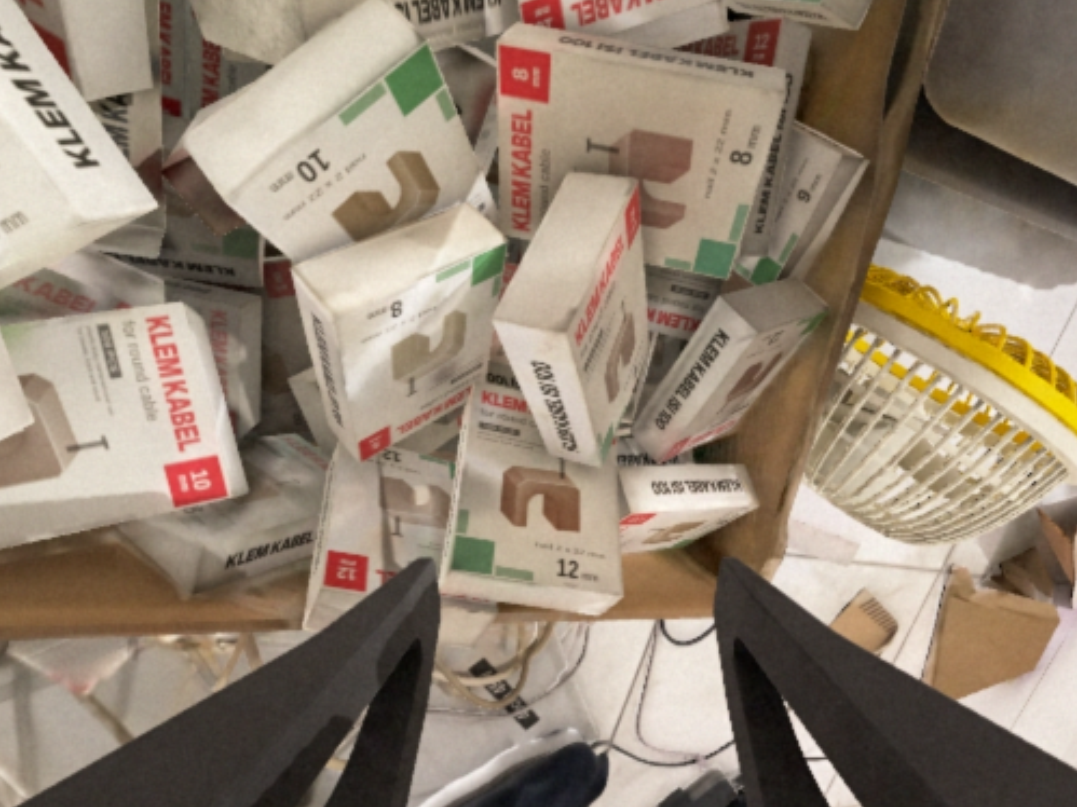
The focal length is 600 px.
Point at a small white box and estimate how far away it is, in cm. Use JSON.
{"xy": [590, 270], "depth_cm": 17.8}
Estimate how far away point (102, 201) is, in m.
0.131
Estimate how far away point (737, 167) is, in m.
0.197
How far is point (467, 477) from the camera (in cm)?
23.0
